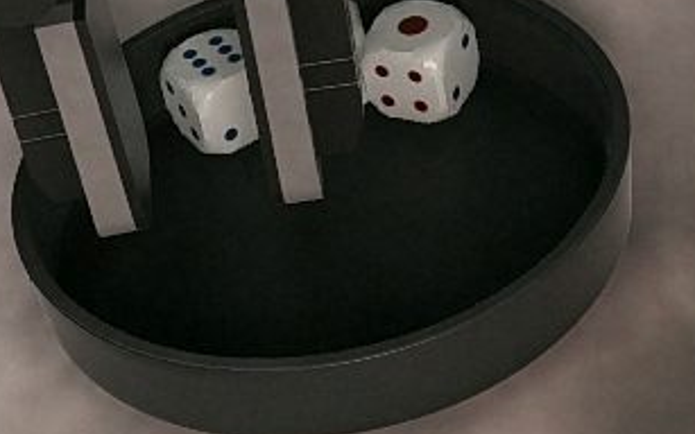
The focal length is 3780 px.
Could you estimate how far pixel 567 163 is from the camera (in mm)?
507

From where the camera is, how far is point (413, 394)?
1.553 feet

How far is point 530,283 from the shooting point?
1.550 feet

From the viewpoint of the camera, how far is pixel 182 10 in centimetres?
52.8

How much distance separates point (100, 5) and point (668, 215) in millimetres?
80

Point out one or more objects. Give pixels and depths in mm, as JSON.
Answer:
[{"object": "white die", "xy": [426, 73], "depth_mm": 512}]

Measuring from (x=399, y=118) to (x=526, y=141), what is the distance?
0.063ft

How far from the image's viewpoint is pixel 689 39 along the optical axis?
52.5cm

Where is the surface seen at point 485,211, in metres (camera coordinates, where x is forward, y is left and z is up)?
(0.502, -0.018, 0.001)

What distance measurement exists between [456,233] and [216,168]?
3.9 cm

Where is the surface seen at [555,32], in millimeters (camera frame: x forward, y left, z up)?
(513, -28, 25)

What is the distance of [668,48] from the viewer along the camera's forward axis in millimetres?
524

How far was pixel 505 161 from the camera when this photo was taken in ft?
1.671

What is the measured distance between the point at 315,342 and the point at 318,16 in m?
0.042

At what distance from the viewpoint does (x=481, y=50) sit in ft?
1.729
